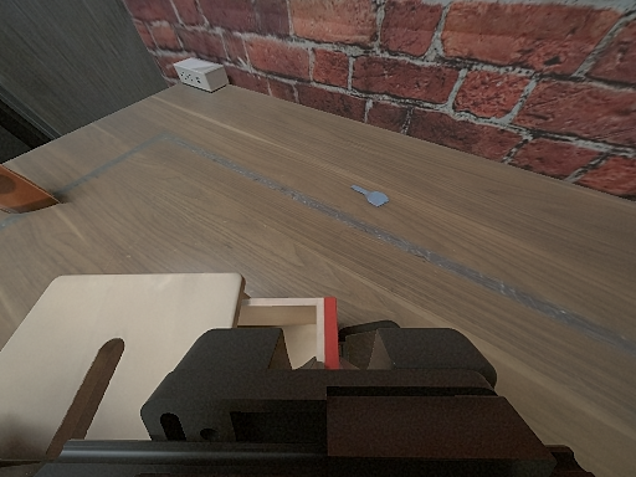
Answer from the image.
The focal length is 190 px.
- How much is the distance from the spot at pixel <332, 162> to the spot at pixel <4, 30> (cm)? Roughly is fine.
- Going straight from the spot at pixel <332, 162> to the spot at pixel <4, 30> covers 178cm.
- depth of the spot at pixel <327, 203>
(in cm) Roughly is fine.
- Looking through the camera, the spot at pixel <327, 203> is about 33cm away.
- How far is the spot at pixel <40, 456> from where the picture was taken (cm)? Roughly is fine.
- The estimated depth of the spot at pixel <40, 456> from the camera is 10cm.
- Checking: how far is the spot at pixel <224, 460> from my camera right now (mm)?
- Looking through the camera, the spot at pixel <224, 460> is about 30mm away.
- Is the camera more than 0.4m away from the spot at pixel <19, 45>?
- Yes.
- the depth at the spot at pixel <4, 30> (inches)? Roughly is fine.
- Measured from the camera, the spot at pixel <4, 30> is 36in away.
